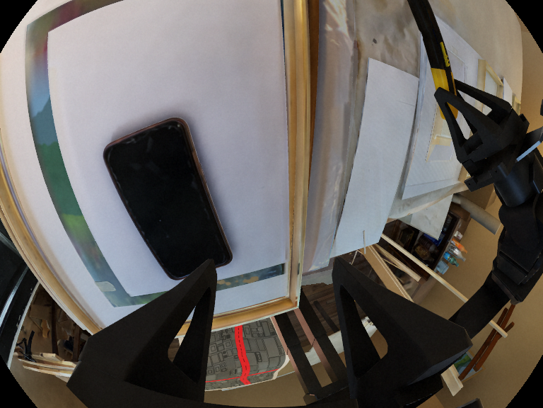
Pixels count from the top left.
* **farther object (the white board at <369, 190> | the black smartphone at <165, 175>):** white board
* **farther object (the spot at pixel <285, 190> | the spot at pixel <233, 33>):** spot at pixel <285, 190>
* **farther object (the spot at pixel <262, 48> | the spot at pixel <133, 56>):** spot at pixel <262, 48>
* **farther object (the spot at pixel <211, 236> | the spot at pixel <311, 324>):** spot at pixel <311, 324>
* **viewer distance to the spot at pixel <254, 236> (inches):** 8.6
